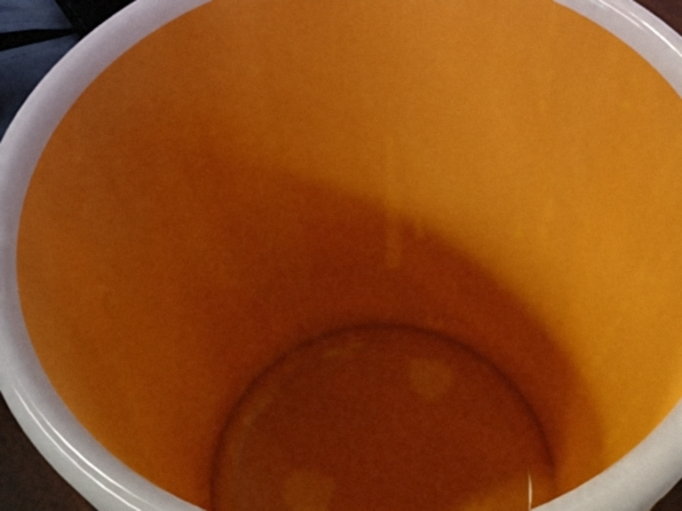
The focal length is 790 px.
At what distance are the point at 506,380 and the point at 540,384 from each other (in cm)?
1.2

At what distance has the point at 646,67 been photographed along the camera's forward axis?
0.10 meters

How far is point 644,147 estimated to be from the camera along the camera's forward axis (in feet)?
0.34

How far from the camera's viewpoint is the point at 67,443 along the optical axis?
7.0 centimetres

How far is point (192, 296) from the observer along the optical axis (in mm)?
147

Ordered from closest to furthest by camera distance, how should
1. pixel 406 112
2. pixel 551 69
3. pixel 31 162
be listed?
1. pixel 31 162
2. pixel 551 69
3. pixel 406 112

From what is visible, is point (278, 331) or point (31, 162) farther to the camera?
point (278, 331)

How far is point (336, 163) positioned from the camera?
14.5 centimetres

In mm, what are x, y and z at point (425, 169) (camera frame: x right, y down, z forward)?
(16, -16, 145)

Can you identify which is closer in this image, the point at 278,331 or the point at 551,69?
the point at 551,69

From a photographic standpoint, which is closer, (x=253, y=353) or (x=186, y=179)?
(x=186, y=179)

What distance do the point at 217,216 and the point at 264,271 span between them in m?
0.03

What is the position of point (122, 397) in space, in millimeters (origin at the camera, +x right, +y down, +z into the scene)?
(-33, 22, 120)

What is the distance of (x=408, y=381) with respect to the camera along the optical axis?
0.19m

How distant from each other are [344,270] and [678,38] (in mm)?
94

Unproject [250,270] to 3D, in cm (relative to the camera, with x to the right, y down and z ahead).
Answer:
(-1.8, 0.3, 15.9)

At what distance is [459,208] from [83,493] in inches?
3.84

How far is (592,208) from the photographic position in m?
0.12

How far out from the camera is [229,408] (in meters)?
0.18

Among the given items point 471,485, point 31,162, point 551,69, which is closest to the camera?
point 31,162

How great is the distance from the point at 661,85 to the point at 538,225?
0.150 feet

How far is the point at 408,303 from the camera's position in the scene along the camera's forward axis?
186mm
